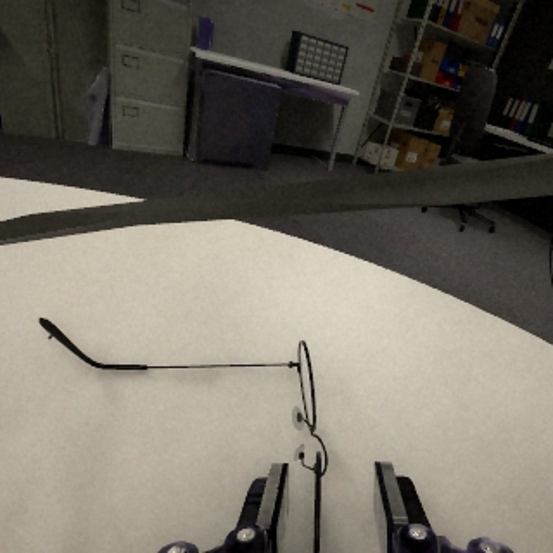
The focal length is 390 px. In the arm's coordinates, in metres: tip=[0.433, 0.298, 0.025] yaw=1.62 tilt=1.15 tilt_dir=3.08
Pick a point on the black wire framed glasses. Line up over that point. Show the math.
Black wire framed glasses: at (50, 330)
Where the gripper would land: (317, 515)
Offset right in the image ≈ -0.139 m
Offset up in the image ≈ 0.053 m
Image right, in the arm's axes = (cos(yaw), sin(yaw)) = (cos(1.62), sin(1.62)) = (-0.049, 0.999)
Image up, in the arm's axes = (-sin(yaw), cos(yaw)) = (-0.999, -0.049)
Move = offset right × image right + offset up × image up = -0.139 × (-0.049, 0.999) + 0.053 × (-0.999, -0.049) = (-0.046, -0.141) m
Goal = tip + move = (0.433, 0.298) + (-0.046, -0.141) = (0.387, 0.157) m
Distance to move = √((-0.046)² + (-0.141)²) = 0.148 m
Lined up before the move (within 0.02 m)? 0.148 ≥ 0.02, so no
